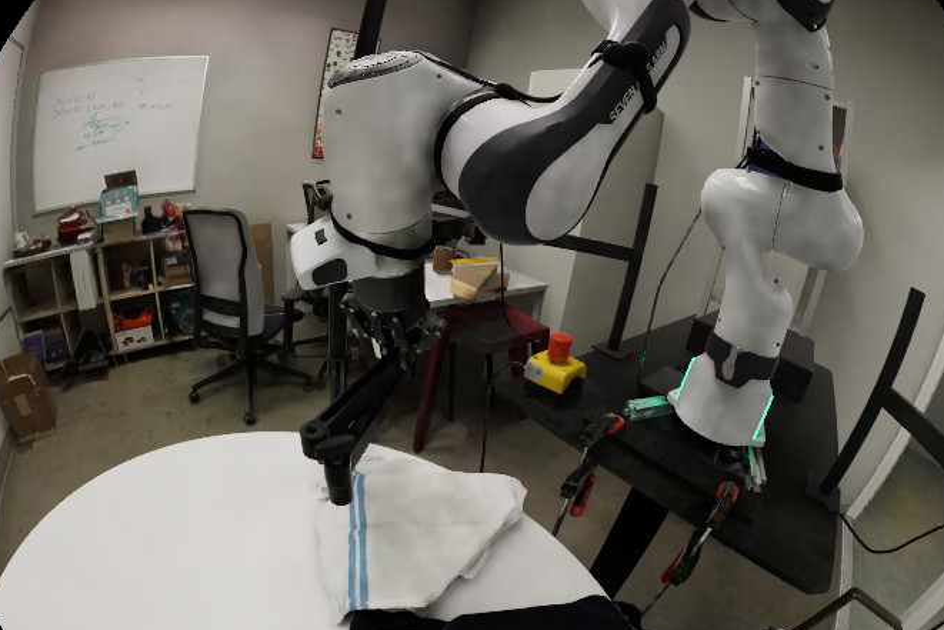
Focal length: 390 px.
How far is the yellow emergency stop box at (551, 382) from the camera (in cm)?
64.1
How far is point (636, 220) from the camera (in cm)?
201.3
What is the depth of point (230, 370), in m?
1.740
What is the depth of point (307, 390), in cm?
192.8
